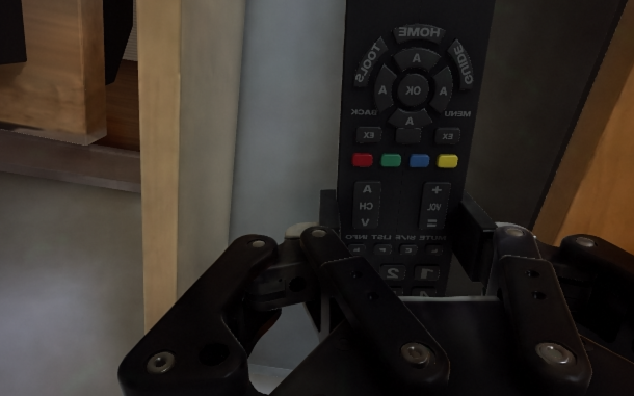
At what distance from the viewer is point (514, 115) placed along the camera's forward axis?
41.4cm

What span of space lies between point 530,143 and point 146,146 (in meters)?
0.380

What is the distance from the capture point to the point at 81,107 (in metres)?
0.230

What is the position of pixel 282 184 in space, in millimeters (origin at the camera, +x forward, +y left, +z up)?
(455, 40, 15)

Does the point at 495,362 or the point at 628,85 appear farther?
the point at 628,85

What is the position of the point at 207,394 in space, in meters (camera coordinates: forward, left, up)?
(0.074, 0.021, -0.037)

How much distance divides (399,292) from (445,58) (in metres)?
0.093

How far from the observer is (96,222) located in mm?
725

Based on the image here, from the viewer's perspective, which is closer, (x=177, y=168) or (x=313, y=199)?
(x=177, y=168)

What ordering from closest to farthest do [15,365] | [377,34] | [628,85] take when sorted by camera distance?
[377,34] < [628,85] < [15,365]

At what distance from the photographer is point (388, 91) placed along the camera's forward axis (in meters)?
0.135

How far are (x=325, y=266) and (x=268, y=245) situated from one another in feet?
0.077

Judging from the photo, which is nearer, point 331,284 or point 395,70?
point 331,284

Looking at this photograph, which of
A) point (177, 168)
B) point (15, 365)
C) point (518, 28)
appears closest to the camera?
point (177, 168)

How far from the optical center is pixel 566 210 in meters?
0.209

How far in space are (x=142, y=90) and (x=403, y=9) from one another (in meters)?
0.175

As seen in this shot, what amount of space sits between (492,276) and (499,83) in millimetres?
345

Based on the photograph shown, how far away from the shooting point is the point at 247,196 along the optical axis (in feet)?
1.520

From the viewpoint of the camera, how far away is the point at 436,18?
0.127 metres

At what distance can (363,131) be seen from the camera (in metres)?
0.140

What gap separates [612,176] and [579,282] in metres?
0.112

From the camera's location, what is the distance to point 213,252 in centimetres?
41.5

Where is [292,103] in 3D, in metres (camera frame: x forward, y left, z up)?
(0.418, 0.026, 0.100)
